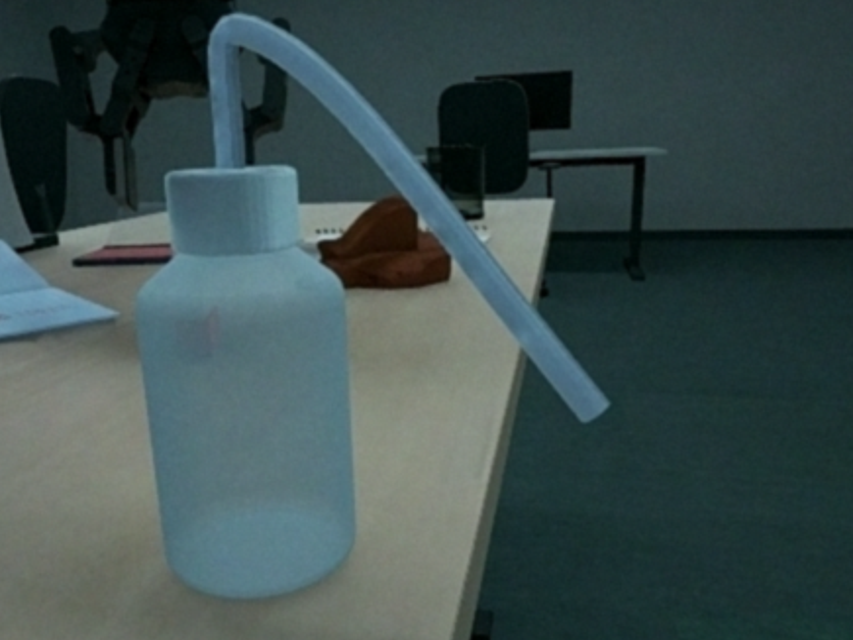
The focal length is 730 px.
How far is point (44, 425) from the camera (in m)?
0.314
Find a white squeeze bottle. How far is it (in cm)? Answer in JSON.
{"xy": [267, 411], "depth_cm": 17.1}
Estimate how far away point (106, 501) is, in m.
0.243
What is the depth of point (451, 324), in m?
0.452
